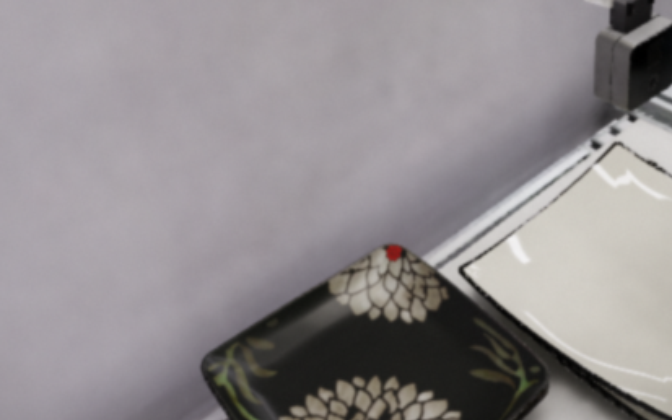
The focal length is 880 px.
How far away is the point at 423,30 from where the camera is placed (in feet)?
2.32

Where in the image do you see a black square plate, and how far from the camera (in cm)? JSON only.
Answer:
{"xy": [324, 419], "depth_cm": 63.3}

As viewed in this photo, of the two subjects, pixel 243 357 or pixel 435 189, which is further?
pixel 435 189

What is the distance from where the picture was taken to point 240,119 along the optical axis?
63.2 cm

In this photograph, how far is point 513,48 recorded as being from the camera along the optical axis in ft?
2.61

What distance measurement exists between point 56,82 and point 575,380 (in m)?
0.41

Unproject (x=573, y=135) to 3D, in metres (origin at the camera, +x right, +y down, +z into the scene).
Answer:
(0.256, -0.080, 0.934)

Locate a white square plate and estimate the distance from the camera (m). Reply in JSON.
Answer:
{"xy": [651, 282], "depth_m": 0.681}

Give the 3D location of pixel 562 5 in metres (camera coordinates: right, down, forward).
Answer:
(0.212, -0.192, 0.812)

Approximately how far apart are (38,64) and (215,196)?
6.82 inches

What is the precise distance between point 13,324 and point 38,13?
0.21 metres

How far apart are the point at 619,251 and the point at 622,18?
31.1 cm

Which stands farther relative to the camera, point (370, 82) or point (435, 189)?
point (435, 189)

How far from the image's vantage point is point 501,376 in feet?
2.07

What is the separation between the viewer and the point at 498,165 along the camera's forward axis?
2.849ft

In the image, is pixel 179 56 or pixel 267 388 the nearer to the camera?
pixel 179 56

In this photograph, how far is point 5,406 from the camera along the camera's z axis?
0.62 meters

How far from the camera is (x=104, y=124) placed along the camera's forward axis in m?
0.57

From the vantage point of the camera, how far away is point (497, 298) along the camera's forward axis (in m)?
0.67
